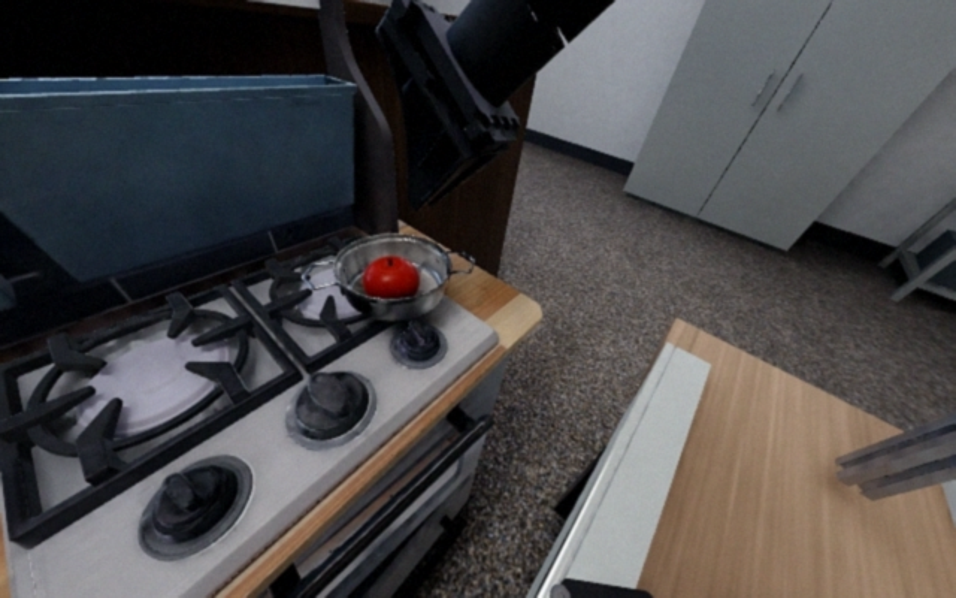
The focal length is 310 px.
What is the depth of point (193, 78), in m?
0.24
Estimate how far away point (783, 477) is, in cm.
23.4
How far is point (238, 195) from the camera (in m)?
0.27
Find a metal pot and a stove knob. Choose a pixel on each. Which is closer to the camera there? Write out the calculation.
Metal pot: pixel (435, 271), depth ~ 31.3 cm
Stove knob: pixel (202, 492), depth ~ 16.3 cm
Compare the depths: 16.3 < 31.3
Answer: stove knob
